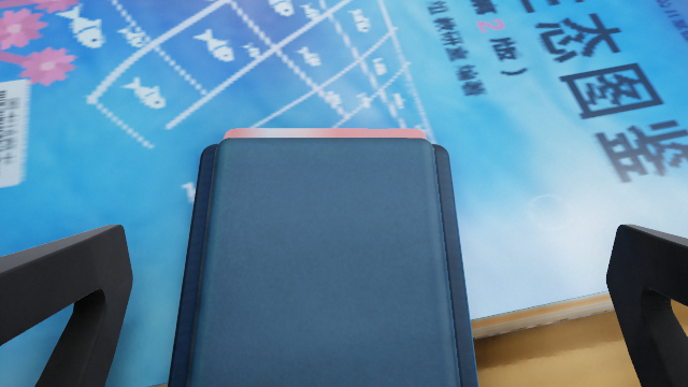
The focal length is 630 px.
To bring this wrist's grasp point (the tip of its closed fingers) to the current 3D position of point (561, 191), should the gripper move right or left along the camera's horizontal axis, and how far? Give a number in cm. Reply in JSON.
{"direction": "right", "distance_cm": 5.0}

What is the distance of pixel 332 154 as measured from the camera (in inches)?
6.23

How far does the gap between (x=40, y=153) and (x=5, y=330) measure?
0.296ft

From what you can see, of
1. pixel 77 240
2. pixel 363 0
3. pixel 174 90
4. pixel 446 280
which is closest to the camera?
pixel 77 240

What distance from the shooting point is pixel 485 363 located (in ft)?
0.494

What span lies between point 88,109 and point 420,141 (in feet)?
0.298

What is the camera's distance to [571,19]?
0.635 feet

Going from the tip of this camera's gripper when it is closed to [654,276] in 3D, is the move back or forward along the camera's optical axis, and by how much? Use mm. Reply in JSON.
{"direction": "back", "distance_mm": 18}

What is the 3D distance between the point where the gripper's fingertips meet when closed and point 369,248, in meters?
0.014

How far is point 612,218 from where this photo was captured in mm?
155

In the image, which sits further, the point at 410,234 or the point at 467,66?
the point at 467,66

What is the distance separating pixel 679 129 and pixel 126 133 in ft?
0.487

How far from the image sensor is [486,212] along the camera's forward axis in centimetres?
15.6

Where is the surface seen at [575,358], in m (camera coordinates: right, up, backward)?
(0.056, -0.040, -0.152)

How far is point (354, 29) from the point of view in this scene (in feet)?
0.627

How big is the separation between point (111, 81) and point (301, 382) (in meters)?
0.104

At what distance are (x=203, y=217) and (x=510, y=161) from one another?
7.9cm

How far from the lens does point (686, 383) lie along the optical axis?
0.353 ft

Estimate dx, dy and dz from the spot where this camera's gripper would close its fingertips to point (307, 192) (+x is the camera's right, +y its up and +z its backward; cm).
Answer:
(-1.4, 1.2, -2.2)

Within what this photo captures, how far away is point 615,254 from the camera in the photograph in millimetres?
128

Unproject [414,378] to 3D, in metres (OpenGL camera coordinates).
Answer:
(0.014, -0.037, -0.127)

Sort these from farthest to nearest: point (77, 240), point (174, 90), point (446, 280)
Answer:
point (174, 90)
point (446, 280)
point (77, 240)

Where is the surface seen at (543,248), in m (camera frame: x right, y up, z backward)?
(0.048, -0.013, -0.150)

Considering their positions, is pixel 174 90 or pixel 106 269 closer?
pixel 106 269

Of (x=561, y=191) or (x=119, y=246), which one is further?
(x=561, y=191)

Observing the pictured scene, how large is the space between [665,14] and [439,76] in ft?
0.250

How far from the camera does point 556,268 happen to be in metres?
0.147
